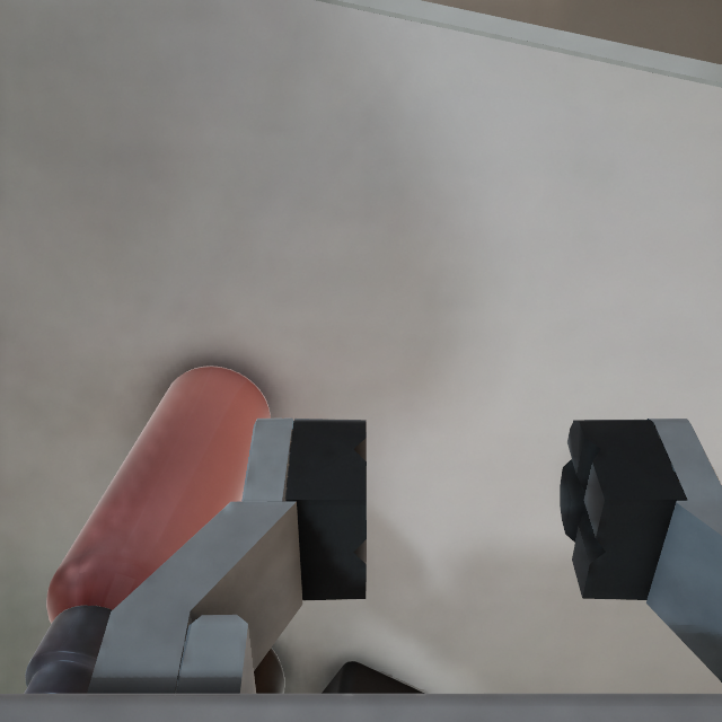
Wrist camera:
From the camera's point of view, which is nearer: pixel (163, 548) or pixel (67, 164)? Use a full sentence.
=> Of pixel (163, 548) and pixel (67, 164), the lower depth value goes to pixel (163, 548).
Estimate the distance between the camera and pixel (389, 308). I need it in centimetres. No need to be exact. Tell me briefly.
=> Looking through the camera, pixel (389, 308) is about 21cm away.
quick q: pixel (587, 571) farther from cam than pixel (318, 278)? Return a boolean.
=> False
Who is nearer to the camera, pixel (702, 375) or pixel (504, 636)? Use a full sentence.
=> Of pixel (702, 375) and pixel (504, 636), nearest the camera position is pixel (702, 375).
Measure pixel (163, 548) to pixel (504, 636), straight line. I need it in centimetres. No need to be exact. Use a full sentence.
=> The direct distance between pixel (163, 548) and pixel (504, 636) works out to 13cm.
